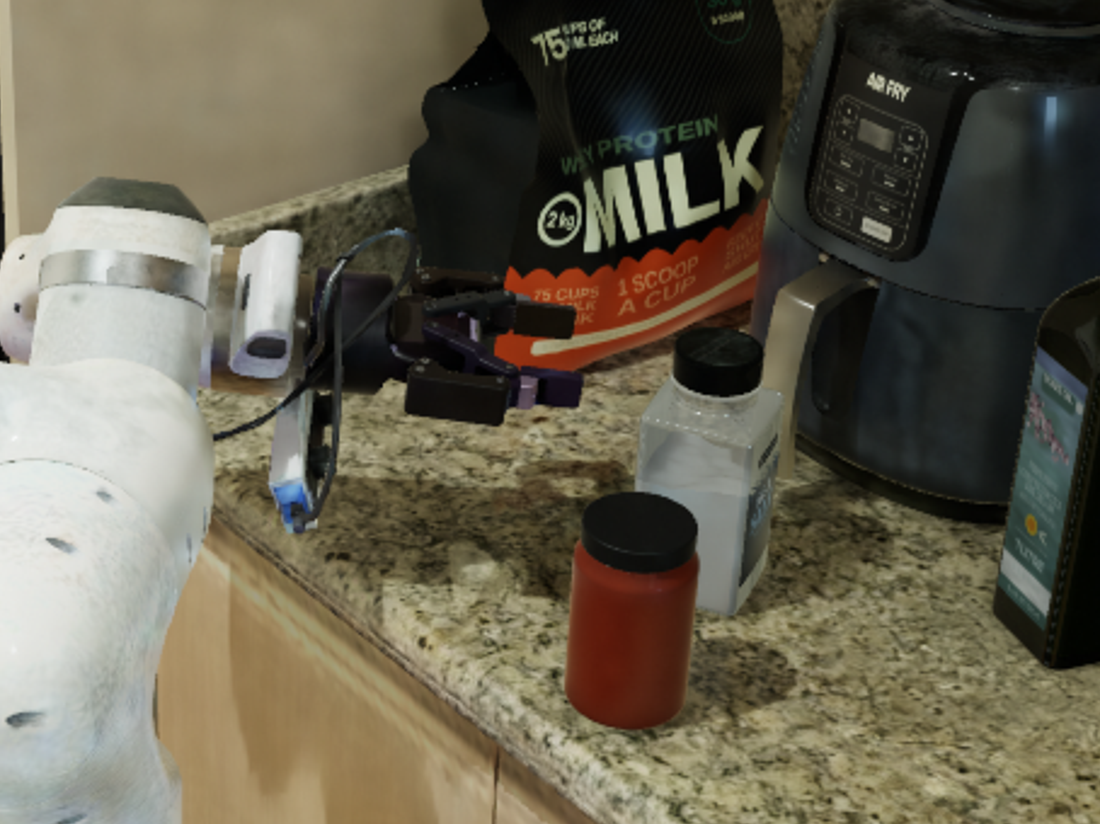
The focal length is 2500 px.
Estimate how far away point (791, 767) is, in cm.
142.2
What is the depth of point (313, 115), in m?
1.813
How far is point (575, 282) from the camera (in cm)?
176.8
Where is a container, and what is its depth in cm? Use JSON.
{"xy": [682, 444], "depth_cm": 151.2}
